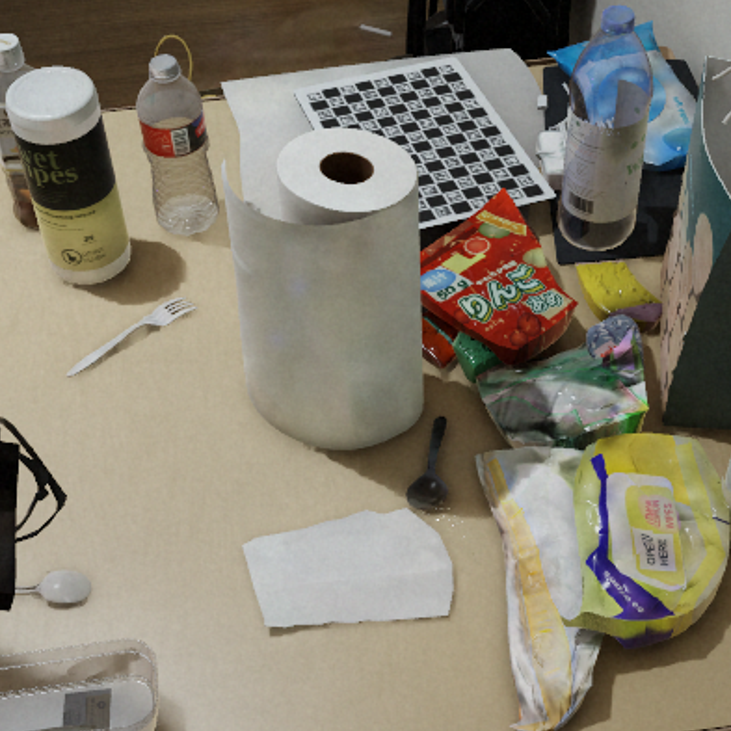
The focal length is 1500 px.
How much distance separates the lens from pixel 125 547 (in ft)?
4.350

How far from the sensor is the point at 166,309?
59.93 inches

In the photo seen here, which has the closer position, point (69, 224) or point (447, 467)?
point (447, 467)

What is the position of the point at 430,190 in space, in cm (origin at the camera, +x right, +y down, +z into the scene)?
(6.8, -18.3, 157.8)

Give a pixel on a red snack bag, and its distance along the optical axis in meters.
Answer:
(491,291), 1.445 meters

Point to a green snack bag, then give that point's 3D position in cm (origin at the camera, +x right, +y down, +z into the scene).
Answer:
(590, 398), at (20.3, 3.0, 135.3)

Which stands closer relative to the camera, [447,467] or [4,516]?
[4,516]

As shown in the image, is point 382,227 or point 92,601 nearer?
point 382,227

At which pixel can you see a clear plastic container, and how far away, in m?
[64, 676], 1.216 m

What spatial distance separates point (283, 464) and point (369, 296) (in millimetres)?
210

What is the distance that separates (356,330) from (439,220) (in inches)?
11.67

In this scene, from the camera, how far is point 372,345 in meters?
1.300

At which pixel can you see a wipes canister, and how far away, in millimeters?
[84, 196], 1470 millimeters

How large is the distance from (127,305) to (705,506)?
0.618 m

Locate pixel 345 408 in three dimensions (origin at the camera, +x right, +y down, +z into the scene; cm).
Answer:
(-1.8, 3.8, 134.9)

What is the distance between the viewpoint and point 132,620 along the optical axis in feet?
4.177

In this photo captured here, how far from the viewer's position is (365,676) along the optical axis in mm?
1227

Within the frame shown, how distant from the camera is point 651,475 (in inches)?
51.12

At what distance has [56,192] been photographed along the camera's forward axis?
1.461 meters

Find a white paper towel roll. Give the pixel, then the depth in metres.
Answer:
(326,376), 1.319 metres

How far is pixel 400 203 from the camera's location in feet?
3.946

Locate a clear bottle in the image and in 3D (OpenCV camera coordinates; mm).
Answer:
[618,140], at (243, -216, 1448)

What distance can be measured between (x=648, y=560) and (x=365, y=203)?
14.96 inches
